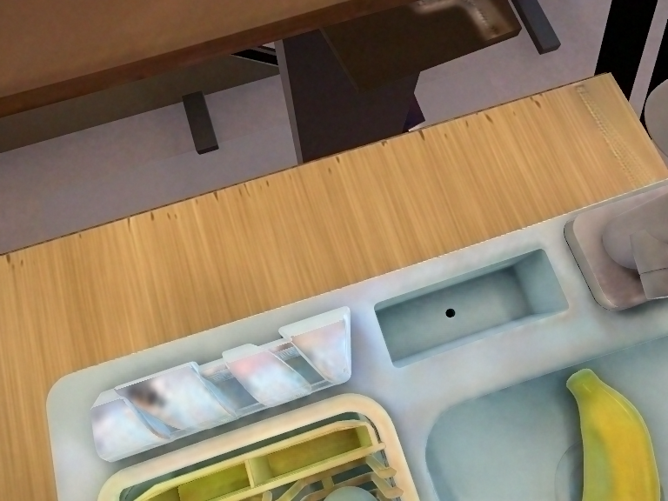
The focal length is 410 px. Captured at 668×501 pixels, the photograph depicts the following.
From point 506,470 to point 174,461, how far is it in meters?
0.184

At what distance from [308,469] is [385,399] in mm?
46

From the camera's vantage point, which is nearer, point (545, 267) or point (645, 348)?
point (545, 267)

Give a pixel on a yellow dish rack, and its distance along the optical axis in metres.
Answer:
(319, 457), 0.217 metres

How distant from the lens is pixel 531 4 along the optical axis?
1.228 meters

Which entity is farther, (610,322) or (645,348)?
(645,348)

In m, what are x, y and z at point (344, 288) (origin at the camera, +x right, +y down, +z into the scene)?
(0.005, 0.019, 0.205)

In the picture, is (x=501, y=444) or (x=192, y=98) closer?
(x=501, y=444)

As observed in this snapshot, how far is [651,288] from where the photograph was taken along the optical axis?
0.572 ft

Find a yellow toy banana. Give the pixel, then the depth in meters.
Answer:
(633, 470), 0.214 meters

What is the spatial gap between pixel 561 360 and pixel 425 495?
0.294 ft

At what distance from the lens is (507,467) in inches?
9.39

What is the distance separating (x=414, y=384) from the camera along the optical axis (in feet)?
0.636

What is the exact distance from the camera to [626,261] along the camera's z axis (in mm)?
194

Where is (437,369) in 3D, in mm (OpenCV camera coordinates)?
(49, 57, 196)

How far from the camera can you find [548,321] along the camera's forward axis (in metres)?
0.201

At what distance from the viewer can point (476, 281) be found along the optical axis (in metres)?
0.244

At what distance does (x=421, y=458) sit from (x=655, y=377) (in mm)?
170

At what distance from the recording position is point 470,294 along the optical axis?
0.794 feet
